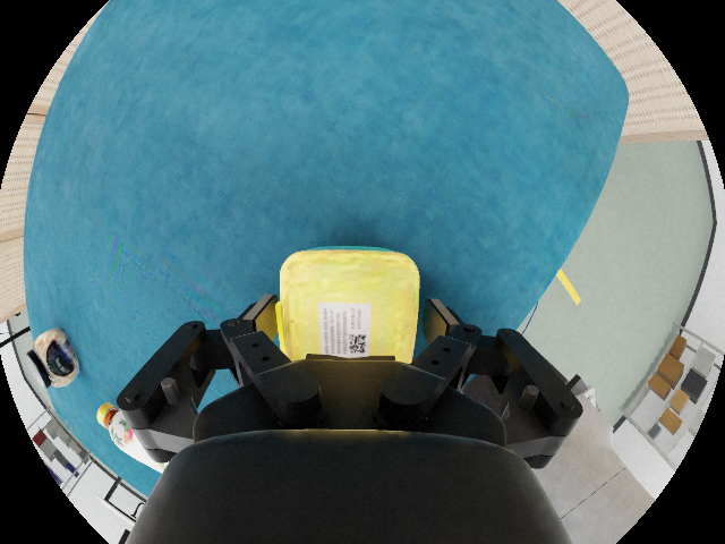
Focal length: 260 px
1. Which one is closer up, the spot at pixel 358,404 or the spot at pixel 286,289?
Of the two, the spot at pixel 358,404 and the spot at pixel 286,289, the one nearest the camera is the spot at pixel 358,404.
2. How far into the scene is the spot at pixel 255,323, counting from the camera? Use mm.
The estimated depth of the spot at pixel 255,323 from the camera is 106 mm.
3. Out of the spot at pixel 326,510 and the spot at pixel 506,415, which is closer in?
In the depth comparison of the spot at pixel 326,510 and the spot at pixel 506,415, the closer one is the spot at pixel 326,510.
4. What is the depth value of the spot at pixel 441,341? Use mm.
The estimated depth of the spot at pixel 441,341 from the camera is 83 mm.
